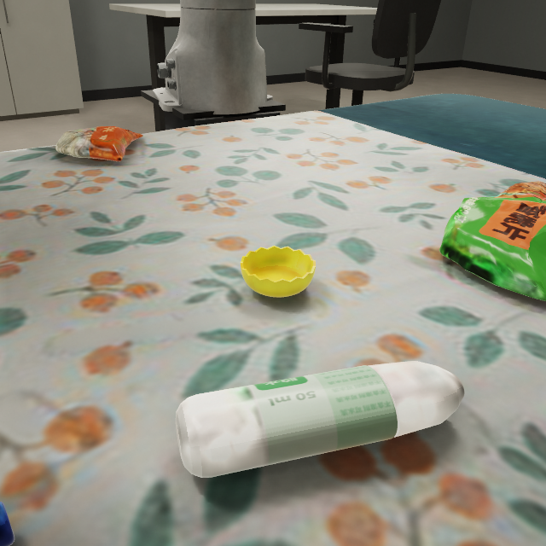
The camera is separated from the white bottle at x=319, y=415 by 21.4 centimeters.
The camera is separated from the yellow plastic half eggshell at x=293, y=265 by 36.3 centimeters.
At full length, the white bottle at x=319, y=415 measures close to 8.7 centimeters.
